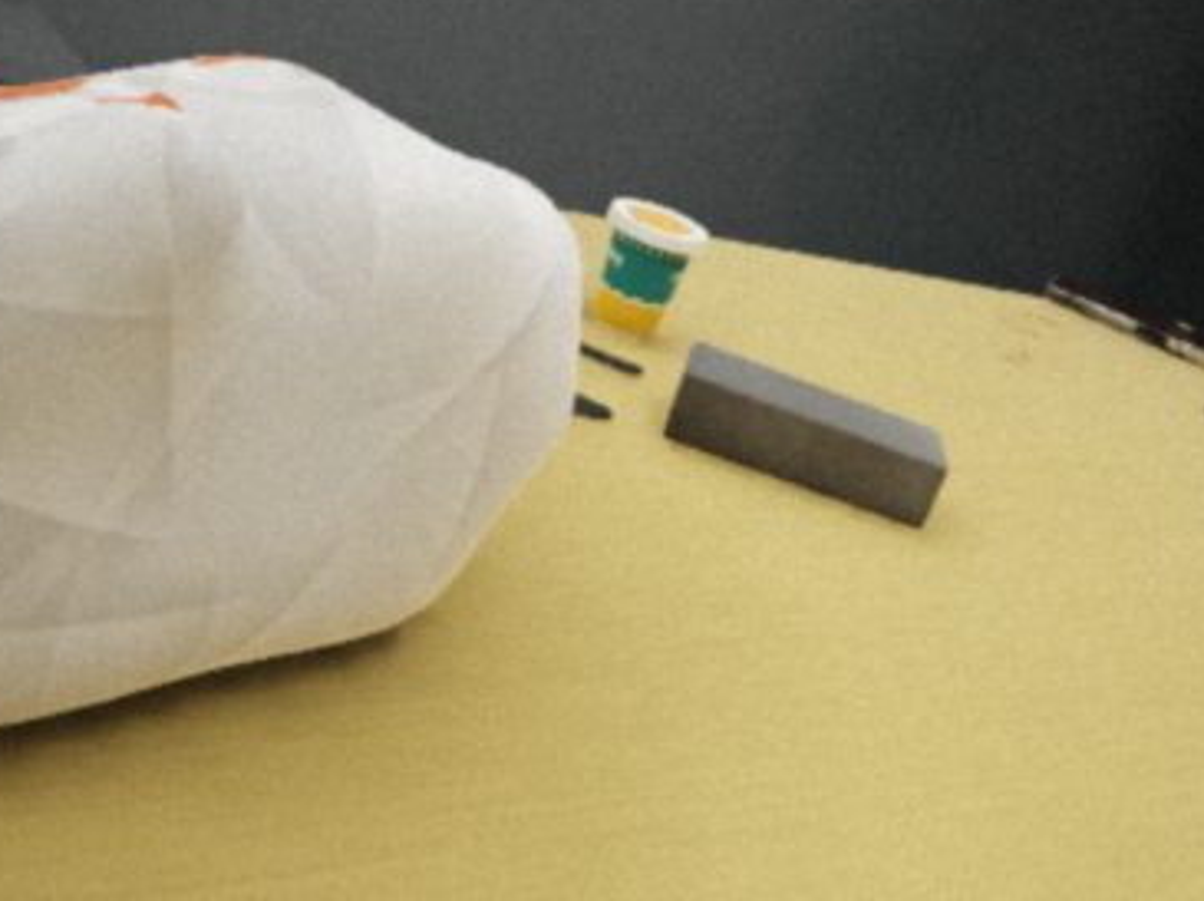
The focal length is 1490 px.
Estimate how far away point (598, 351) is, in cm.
70.4
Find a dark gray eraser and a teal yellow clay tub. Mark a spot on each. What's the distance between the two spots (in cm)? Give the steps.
Dark gray eraser: at (743, 391), depth ≈ 63.3 cm
Teal yellow clay tub: at (638, 292), depth ≈ 74.7 cm
Difference in the image plane ≈ 7.7 cm
Depth difference = 74.7 - 63.3 = 11.4 cm
Distance = √(difference in the image plane² + depth difference²) = √(7.7² + 11.4²) = 13.8 cm
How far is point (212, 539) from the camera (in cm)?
32.0
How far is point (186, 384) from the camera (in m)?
0.29
